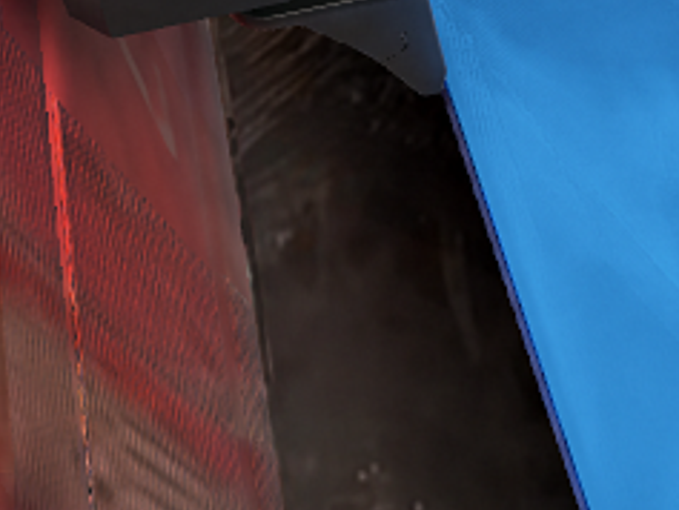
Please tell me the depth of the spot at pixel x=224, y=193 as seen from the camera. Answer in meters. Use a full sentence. The spot at pixel x=224, y=193 has a depth from the camera of 0.329 m.
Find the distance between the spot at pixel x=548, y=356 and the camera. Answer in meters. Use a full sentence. Looking through the camera, the spot at pixel x=548, y=356 is about 0.265 m away.
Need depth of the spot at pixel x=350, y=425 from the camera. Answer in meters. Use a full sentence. The spot at pixel x=350, y=425 sits 0.311 m from the camera.
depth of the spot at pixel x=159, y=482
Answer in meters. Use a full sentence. The depth of the spot at pixel x=159, y=482 is 0.245 m.
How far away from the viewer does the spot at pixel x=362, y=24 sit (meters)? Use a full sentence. The z-distance from the camera to the spot at pixel x=362, y=24 is 0.237 m.
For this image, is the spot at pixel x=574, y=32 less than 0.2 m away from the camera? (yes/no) No.
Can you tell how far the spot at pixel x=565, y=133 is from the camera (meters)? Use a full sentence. The spot at pixel x=565, y=133 lies at roughly 0.285 m from the camera.
